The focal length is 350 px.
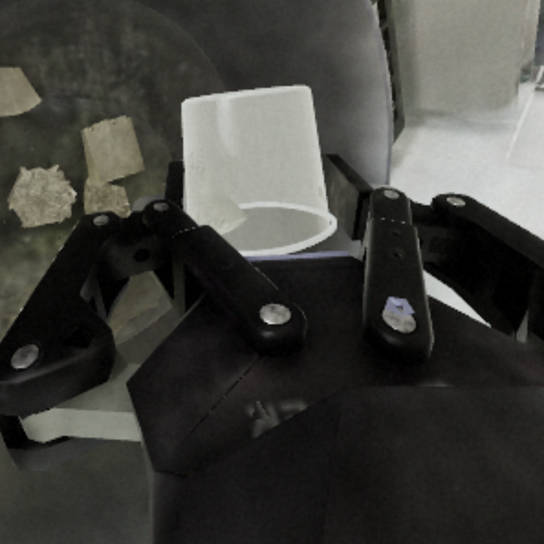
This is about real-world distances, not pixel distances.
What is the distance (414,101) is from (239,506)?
0.602 meters

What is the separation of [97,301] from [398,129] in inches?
18.82

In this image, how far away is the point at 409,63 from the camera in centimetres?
47.6

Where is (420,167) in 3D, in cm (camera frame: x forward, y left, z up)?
(51.3, -19.6, 16.5)

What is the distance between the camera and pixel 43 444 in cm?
8.0

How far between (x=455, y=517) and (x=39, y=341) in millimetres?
70

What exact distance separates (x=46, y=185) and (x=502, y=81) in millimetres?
544

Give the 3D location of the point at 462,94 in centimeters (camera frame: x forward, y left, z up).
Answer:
(48.7, -25.4, 26.0)

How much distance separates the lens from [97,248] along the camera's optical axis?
9.5cm

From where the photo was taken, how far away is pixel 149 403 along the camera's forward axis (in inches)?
2.86

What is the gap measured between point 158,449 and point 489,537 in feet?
0.148

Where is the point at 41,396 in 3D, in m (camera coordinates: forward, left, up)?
(0.071, 0.045, -0.021)

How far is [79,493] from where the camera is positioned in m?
0.136

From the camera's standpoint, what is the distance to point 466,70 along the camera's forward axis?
17.93 inches

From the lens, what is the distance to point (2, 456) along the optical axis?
12.3 cm

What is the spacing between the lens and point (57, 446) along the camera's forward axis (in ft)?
0.266

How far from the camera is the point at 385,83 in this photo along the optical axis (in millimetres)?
147
